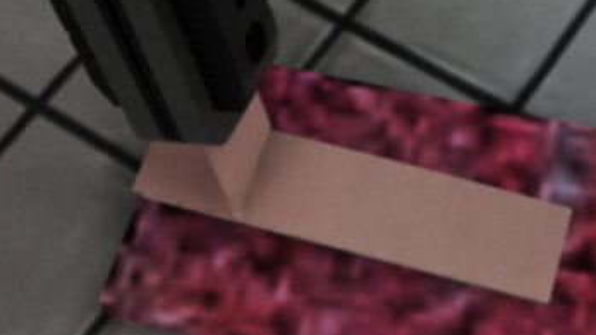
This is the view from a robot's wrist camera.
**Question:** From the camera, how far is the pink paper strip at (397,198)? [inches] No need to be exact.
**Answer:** Depth: 10 in.

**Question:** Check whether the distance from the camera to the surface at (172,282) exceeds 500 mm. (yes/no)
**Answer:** no

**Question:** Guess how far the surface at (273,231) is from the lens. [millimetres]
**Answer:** Roughly 253 mm.

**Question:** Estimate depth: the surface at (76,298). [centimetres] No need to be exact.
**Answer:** 26 cm.

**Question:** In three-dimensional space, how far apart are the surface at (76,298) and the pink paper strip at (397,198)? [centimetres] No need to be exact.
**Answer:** Roughly 6 cm.

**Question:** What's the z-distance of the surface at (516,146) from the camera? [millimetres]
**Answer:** It's 264 mm away.

